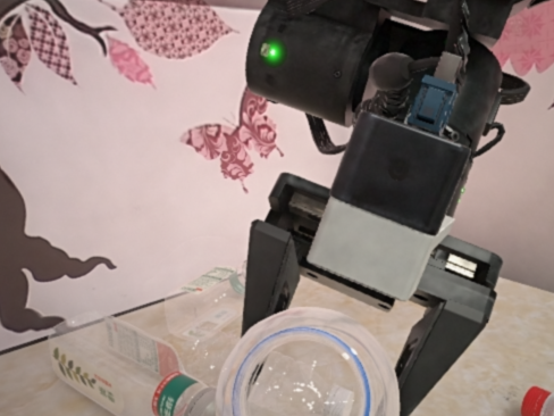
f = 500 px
the spot at (x=472, y=232) observed depth: 81 centimeters.
the spot at (x=32, y=28) range from camera: 57 centimeters.
camera depth of the spot at (x=31, y=59): 58 centimeters.
the spot at (x=266, y=176) range from camera: 82 centimeters.
Euclidean distance the spot at (x=31, y=59) to the spot at (x=191, y=291): 31 centimeters.
camera-to-spot at (x=191, y=291) distance: 55 centimeters.
lens-to-spot at (x=149, y=177) distance: 69 centimeters.
the spot at (x=480, y=78) depth (from camera): 24 centimeters.
